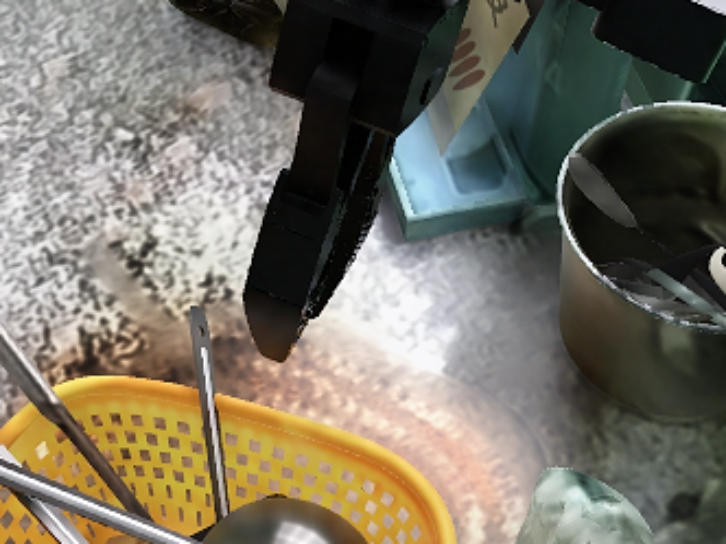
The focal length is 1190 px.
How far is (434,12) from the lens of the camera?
0.450m

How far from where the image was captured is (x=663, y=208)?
2.335 feet

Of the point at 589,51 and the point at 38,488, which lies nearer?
the point at 38,488

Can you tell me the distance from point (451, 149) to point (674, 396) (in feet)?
0.750

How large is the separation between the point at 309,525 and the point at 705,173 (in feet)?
1.066

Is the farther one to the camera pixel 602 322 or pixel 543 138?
pixel 543 138

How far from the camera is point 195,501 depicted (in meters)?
0.610

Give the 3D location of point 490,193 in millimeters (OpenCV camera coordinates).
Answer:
(81, -50, 749)

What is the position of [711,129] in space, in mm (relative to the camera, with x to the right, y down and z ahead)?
(199, -81, 667)

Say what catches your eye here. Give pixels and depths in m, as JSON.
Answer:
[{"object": "long grey metal utensil", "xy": [200, 322], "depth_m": 0.582}]

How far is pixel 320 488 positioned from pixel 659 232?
281 mm

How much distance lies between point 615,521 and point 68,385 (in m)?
0.273

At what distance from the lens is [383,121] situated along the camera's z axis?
450 mm

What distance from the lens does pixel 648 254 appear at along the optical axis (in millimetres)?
733

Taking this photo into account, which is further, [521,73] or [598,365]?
[521,73]

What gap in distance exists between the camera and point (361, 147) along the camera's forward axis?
0.478 meters

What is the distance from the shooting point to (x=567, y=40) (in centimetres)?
64.1

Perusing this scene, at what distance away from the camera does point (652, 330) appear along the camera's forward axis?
1.941 feet
